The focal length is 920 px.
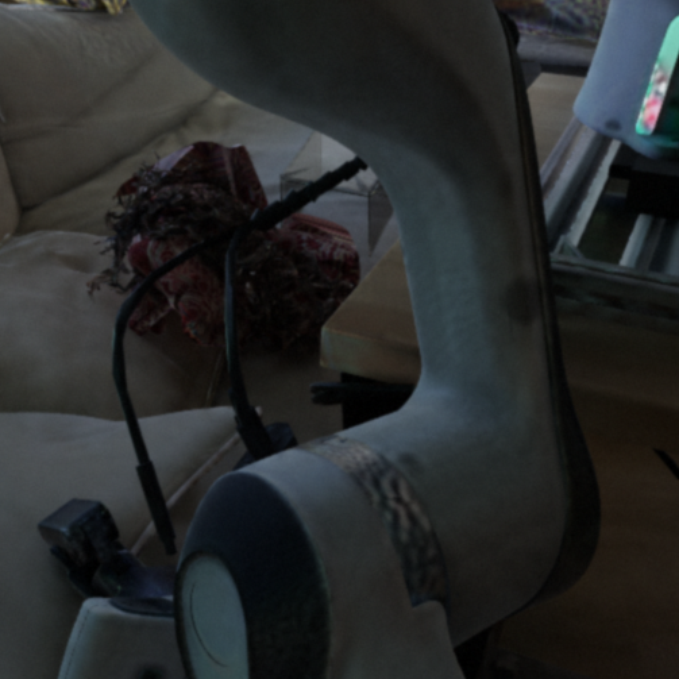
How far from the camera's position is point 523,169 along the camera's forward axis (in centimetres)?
34.5

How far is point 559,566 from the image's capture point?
36.8 cm

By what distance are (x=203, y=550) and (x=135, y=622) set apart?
8.7cm

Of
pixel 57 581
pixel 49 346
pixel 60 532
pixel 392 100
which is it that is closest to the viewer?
pixel 392 100

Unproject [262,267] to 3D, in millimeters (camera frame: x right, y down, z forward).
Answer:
(-85, -78, 1012)

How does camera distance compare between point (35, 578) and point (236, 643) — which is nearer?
point (236, 643)

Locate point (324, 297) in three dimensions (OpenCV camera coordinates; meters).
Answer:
(-0.017, -0.047, 1.040)

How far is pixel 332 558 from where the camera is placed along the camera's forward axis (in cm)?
30.0

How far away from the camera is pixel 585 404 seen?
47.7 centimetres

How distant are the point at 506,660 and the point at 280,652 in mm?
822

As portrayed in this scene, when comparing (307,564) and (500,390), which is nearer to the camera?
(307,564)

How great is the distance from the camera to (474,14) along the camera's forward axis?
0.297m

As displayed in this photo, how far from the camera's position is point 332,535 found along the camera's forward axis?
30.3 centimetres

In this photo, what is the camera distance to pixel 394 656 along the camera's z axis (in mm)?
304

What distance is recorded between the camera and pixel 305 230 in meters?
1.183

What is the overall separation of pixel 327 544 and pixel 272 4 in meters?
0.167

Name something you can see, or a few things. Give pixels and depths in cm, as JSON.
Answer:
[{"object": "red patterned blanket", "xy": [170, 211], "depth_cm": 96.3}]

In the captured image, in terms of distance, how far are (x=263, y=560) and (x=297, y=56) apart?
15.9 cm
